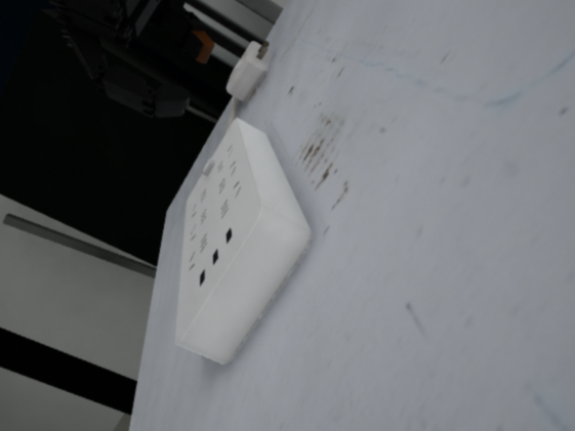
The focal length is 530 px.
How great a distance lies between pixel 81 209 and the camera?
2.251 m

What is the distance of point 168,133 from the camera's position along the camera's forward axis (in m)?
2.185

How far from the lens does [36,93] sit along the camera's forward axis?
6.642 feet

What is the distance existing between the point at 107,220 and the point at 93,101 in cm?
52.1

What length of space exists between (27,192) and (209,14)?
109.7 cm

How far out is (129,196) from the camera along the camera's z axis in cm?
226.6

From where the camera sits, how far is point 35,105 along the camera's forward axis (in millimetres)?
2042

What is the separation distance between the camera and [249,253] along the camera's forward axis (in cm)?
24.5

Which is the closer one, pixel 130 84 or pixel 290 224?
pixel 290 224

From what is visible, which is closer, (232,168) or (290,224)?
(290,224)

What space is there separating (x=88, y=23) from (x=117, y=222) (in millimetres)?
1916

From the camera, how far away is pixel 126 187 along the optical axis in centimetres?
224.8

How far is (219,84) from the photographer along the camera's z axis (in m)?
2.170

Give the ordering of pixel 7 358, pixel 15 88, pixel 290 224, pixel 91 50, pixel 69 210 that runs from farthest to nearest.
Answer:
pixel 69 210 → pixel 15 88 → pixel 7 358 → pixel 91 50 → pixel 290 224

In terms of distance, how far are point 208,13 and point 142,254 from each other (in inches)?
43.85

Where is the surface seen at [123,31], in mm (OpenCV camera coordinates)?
(-151, -170, 484)

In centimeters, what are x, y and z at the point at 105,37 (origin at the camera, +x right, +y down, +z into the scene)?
(-17.4, -17.0, 50.1)
